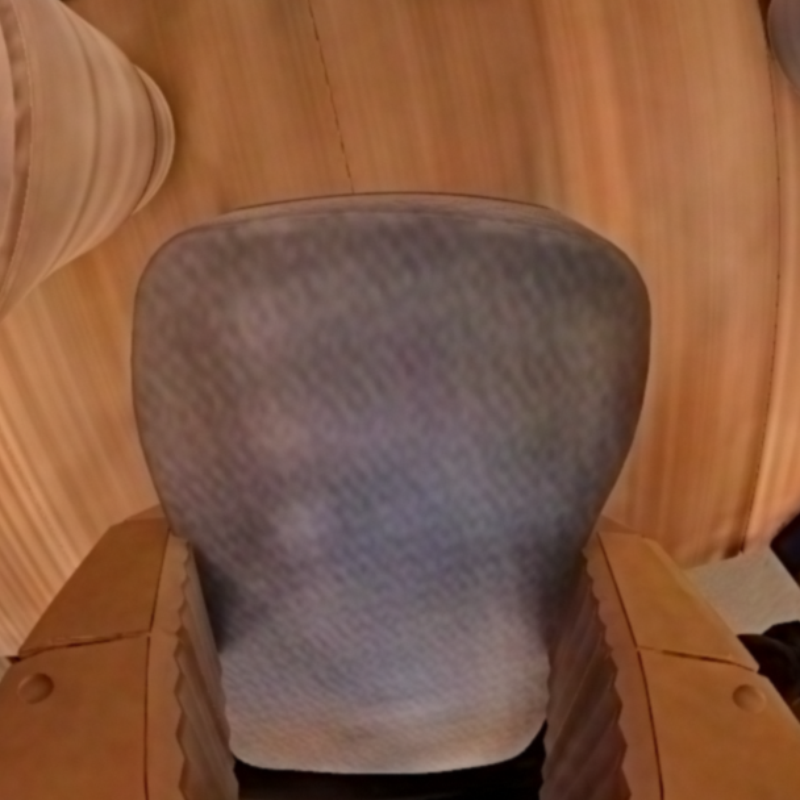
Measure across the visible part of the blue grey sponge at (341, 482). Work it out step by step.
Actual size: about 7.1 cm
Opposite edges: (152, 482), (615, 482)
Apparent size = 615 - 152 = 463 px
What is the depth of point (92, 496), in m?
0.212
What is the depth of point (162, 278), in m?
0.067
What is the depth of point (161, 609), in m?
0.070
